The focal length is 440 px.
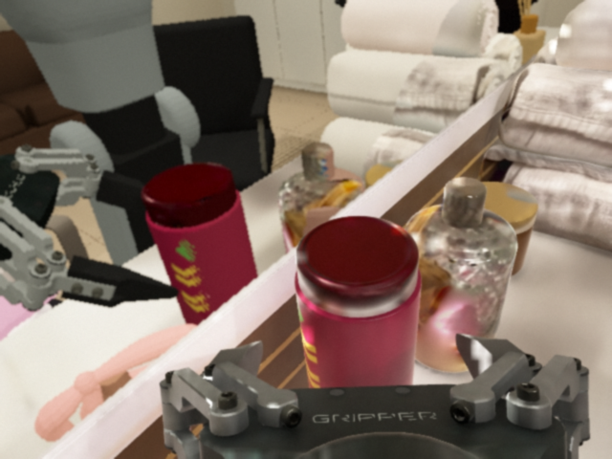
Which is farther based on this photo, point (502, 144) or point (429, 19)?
point (502, 144)

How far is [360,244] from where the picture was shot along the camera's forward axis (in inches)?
8.20

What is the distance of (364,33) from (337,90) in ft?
0.132

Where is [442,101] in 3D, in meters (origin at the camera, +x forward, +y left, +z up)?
(0.390, -0.122, 0.114)

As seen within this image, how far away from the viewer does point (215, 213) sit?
0.218 m

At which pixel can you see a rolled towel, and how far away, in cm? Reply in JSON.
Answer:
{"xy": [544, 120], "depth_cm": 46.6}

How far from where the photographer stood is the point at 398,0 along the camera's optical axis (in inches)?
11.26

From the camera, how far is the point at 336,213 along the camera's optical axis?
1.007 feet

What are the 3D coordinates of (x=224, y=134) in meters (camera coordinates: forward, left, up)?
(0.206, 0.039, 0.045)

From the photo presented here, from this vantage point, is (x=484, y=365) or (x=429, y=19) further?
(x=429, y=19)

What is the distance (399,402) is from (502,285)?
22.0 centimetres

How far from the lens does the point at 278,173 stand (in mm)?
246

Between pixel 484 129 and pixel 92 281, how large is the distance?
453 millimetres

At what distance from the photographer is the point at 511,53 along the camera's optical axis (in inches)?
19.53

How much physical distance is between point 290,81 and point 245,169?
0.053m

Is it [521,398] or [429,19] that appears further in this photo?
[429,19]

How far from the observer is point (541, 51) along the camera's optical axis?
52.0 cm

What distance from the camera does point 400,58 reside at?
0.310 metres
